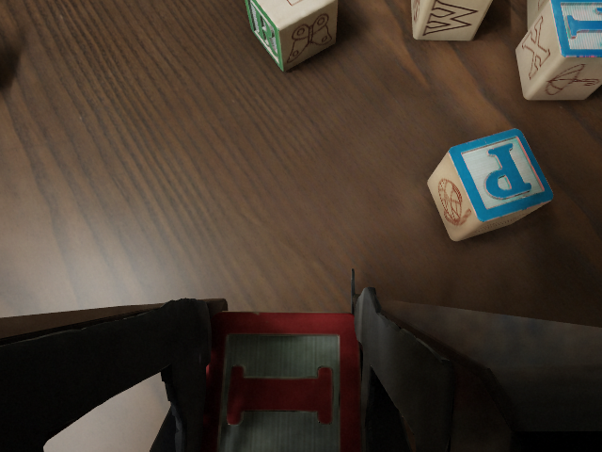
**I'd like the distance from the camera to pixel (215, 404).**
approximately 0.074 m

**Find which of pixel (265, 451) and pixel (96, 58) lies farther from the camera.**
pixel (96, 58)

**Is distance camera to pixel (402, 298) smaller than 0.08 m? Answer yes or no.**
no

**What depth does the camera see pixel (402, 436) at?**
approximately 0.069 m

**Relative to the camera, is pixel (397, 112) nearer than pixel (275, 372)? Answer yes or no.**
no

